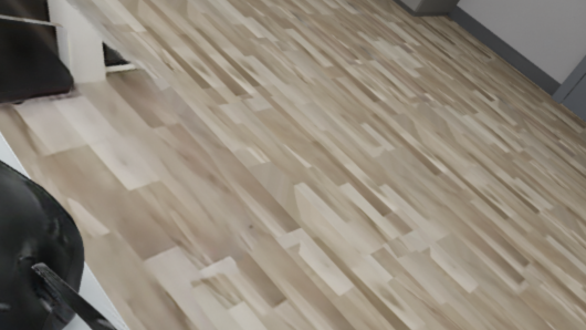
Estimate the real-world distance between the point at (108, 151) and the point at (230, 295). Report lengths in metres. -> roughly 0.48 m
Work out how far the point at (3, 106) is from the camera's viewpoint. Report lengths in metres. -> roughly 1.50 m
From where the camera is, is the point at (105, 210) the more distant one compared to the point at (190, 151)? (Y/N) -> N
Estimate the distance from the camera to the point at (157, 184). Report lengths in metres. -> roughly 1.54 m
From the camera, how far is the point at (108, 151) (metres)? -> roughly 1.55 m
whats closer to the camera the point at (273, 193) or the point at (230, 295) -> the point at (230, 295)
